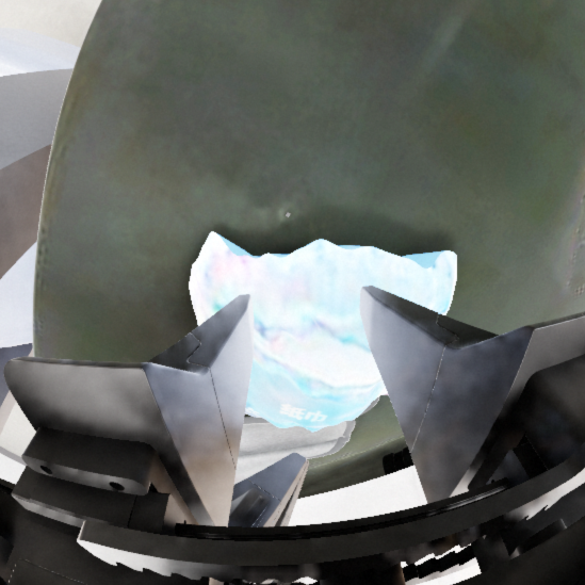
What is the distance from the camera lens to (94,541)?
0.02 m

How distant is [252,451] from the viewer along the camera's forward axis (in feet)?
0.96

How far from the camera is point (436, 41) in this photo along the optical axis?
100 mm

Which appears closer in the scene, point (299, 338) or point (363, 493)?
point (299, 338)

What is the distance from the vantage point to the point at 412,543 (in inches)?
0.99

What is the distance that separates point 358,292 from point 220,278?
62 mm

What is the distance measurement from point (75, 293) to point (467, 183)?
233 millimetres

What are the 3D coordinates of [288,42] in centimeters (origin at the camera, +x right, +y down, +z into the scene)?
(0.0, -9.9, 10.0)

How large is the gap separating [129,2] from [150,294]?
0.15 meters

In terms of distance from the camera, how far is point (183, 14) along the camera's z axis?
8.7 centimetres

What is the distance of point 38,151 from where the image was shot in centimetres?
17.6

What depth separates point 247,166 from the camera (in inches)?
5.20

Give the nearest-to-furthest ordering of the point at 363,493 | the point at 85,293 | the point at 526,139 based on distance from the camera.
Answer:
the point at 526,139
the point at 85,293
the point at 363,493

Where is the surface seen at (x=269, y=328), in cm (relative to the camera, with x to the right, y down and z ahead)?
(-1.0, 1.6, 14.1)

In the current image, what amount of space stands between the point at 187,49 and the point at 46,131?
19.9 cm

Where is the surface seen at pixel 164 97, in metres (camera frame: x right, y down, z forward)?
(-0.052, -0.081, 0.108)

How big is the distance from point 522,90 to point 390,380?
158 millimetres

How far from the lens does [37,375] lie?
0.115ft

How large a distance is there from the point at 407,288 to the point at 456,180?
0.06 metres

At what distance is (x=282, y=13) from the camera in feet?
0.30

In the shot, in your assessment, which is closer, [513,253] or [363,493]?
[513,253]

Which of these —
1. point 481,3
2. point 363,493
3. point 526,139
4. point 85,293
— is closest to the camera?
point 481,3
